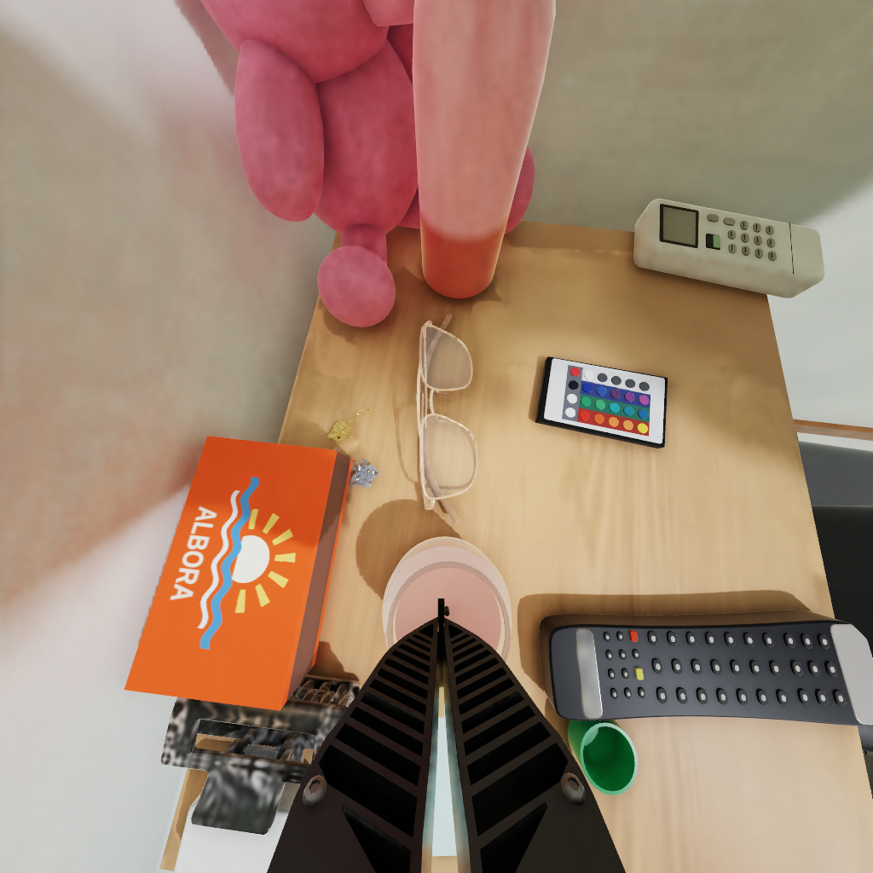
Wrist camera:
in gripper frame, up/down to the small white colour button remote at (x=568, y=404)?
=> Up: 89 mm
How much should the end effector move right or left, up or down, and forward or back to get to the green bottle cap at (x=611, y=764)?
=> Right: 97 mm / down: 115 mm / forward: 51 mm
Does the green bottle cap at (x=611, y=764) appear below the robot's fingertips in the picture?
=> Yes
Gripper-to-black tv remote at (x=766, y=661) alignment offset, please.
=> Right: 185 mm / down: 58 mm
